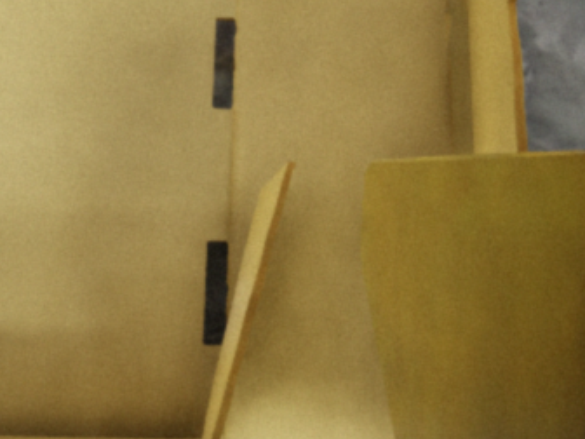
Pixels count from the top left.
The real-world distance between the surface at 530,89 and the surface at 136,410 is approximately 0.099 m.
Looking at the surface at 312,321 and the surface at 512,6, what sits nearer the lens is the surface at 512,6.
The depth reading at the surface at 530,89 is 0.150 m.
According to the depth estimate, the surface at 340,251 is 0.132 m from the camera.
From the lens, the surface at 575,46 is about 0.152 m away.
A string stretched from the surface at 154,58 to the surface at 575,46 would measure 0.086 m.
